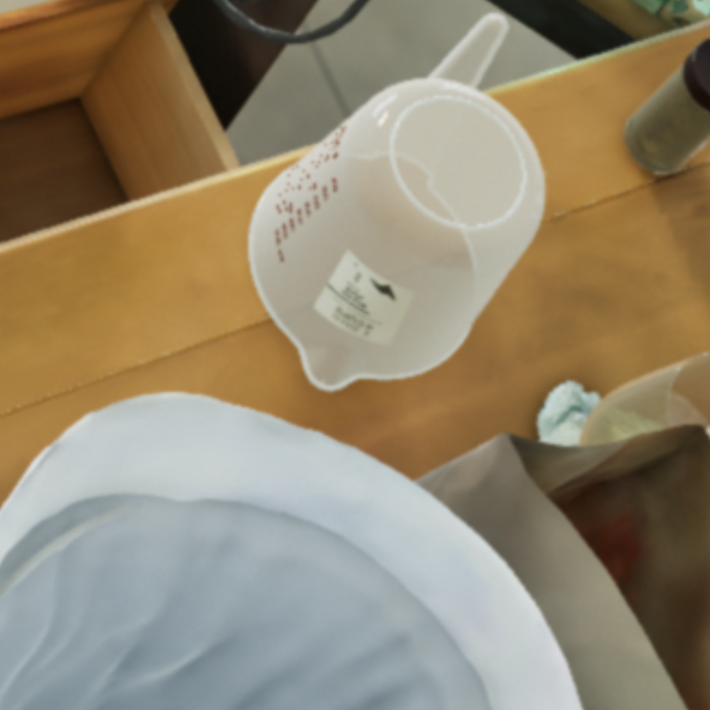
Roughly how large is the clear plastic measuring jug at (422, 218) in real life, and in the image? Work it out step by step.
True span: about 16.3 cm
Edges: (277, 324), (531, 140)
Span in the image = sqrt((531 - 277)^2 + (324 - 140)^2) = 314 px
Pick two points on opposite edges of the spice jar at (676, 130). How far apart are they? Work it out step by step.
True span: about 4.1 cm
Edges: (646, 100), (698, 152)
Span in the image = sqrt((698 - 646)^2 + (152 - 100)^2) = 74 px
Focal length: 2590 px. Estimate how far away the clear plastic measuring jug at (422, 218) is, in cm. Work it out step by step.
Depth = focal length * true span / span in the image = 2590 * 16.3 / 314 = 134.4 cm
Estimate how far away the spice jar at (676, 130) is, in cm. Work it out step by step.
Depth = focal length * true span / span in the image = 2590 * 4.1 / 74 = 143.5 cm
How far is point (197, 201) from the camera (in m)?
1.344
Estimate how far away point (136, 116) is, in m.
1.825
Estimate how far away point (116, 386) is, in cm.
127.9
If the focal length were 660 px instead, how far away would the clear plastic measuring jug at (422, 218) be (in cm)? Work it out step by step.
Depth = focal length * true span / span in the image = 660 * 16.3 / 314 = 34.3 cm
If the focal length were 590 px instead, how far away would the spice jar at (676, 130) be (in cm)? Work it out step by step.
Depth = focal length * true span / span in the image = 590 * 4.1 / 74 = 32.7 cm
